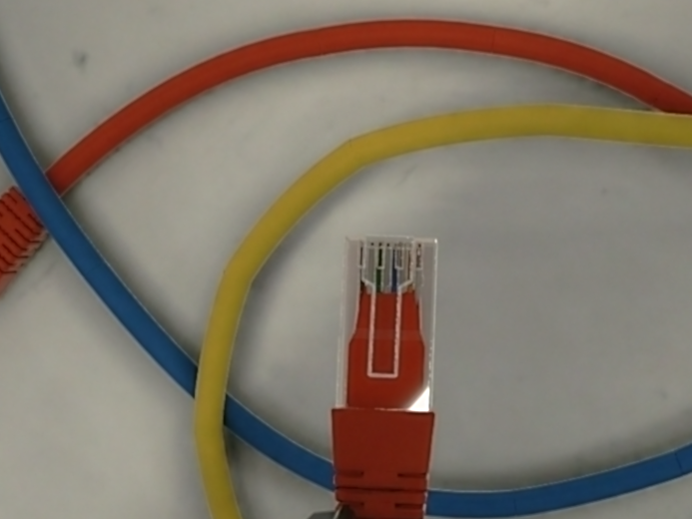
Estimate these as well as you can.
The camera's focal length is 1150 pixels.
Query: Along the line the hand is pointing, how far ahead of the fingertips does the yellow ethernet cable at (268, 225) lie in centimeters? Round it. Answer in JSON.
Result: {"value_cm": 7}
Query: How far sideways must you move the gripper to be aligned with the red ethernet cable at (244, 54) in centimeters? Round it. Answer in JSON. Positive means right.
Result: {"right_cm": -3}
Query: Is the yellow ethernet cable at (268, 225) located on the left relative to the gripper in this image? Answer in JSON.
Result: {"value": true}
Query: what depth is the red ethernet cable at (244, 54) at
Give it in centimeters. Round it. Answer in JSON.
Result: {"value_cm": 21}
